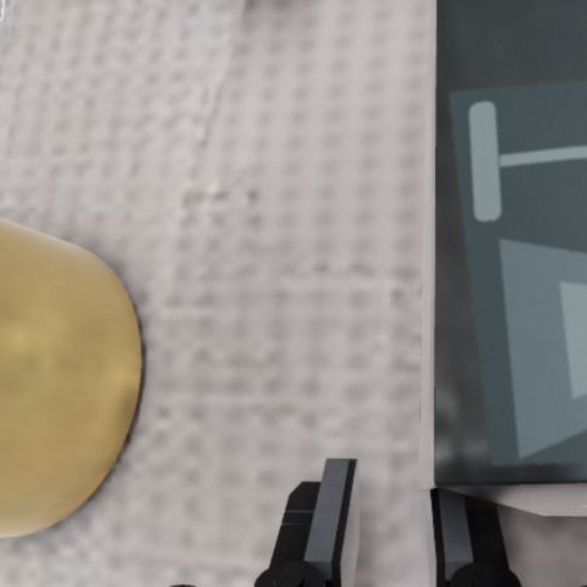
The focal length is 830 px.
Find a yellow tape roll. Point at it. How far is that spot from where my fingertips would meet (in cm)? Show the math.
Where the fingertips would meet: pixel (392, 512), depth ≈ 18.0 cm
Yellow tape roll: pixel (26, 338), depth ≈ 19.9 cm
Forward = object depth - fingertip depth = 19.9 - 18.0 = 1.9 cm
Right of the fingertips ≈ -8.8 cm
Down from the fingertips ≈ -3.7 cm
Distance = √(forward² + right² + down²) = √(1.9² + (-8.8)² + (-3.7)²) = 9.7 cm
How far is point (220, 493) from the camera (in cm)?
22.4
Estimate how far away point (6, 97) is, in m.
0.287
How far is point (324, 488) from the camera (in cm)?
16.9
